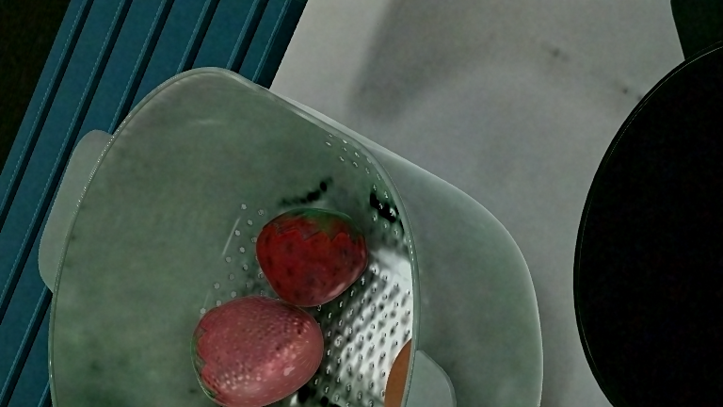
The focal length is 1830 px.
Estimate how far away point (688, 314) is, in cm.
53.3
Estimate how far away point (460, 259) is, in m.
0.625
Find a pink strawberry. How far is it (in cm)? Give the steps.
Location: (253, 371)
Edges: (195, 373), (319, 326)
Size in the image = √((319 - 195)² + (373 - 326)²) = 133 px
True size ≈ 5.7 cm
Distance from the camera = focal length × true size / size in the image = 1830 × 5.7 / 133 = 78.4 cm
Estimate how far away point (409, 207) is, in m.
0.622
